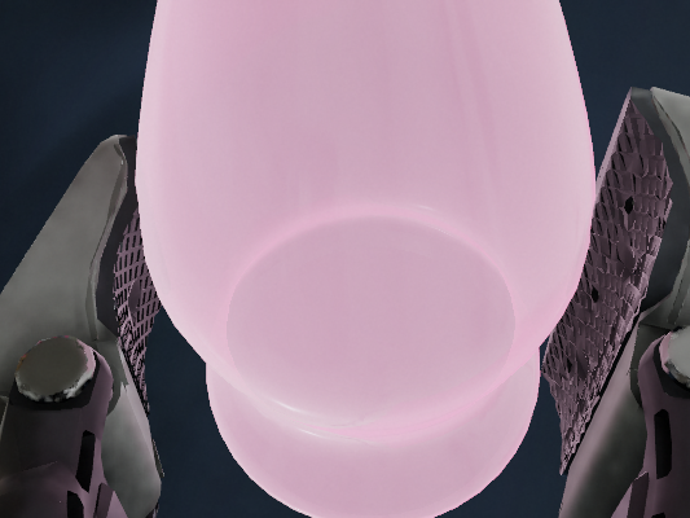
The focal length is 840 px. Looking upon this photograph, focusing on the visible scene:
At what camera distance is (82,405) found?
84 mm

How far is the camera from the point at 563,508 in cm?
11.3

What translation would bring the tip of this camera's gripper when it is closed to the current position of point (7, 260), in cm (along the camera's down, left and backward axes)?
(1.8, 10.6, -12.0)

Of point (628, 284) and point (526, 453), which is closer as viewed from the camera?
point (628, 284)

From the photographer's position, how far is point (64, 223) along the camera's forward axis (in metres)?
0.109

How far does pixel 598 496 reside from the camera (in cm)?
9.9

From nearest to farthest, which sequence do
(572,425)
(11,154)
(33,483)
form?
(33,483) < (572,425) < (11,154)

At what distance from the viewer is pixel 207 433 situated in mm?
223

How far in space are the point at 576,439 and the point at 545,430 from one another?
110 millimetres

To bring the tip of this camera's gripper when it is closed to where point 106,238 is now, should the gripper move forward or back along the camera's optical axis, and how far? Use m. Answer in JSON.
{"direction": "back", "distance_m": 0.025}

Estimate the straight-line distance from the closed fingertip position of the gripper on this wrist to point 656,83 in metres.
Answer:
0.192

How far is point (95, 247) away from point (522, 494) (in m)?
0.145

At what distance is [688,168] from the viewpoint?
8.9 centimetres

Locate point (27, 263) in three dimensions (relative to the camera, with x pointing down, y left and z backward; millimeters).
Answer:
(1, 40, -106)

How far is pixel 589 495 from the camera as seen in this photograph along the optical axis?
3.97 inches

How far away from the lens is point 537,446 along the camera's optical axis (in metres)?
0.220

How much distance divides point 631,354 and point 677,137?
2.4cm

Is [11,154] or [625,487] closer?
[625,487]

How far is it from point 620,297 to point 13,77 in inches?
9.91

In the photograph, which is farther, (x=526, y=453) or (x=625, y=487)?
(x=526, y=453)

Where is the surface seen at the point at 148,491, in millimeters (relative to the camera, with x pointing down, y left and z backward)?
(29, 25, -106)

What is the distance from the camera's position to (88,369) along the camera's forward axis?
0.086 m

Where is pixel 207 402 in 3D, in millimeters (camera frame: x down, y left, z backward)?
(39, 37, -228)

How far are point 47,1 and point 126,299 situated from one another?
24.4 centimetres

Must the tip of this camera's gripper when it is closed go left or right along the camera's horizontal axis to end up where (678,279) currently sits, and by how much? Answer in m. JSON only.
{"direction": "right", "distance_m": 0.030}

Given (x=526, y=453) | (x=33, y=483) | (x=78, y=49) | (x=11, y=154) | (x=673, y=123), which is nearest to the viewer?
(x=33, y=483)

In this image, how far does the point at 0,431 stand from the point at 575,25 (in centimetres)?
27.1
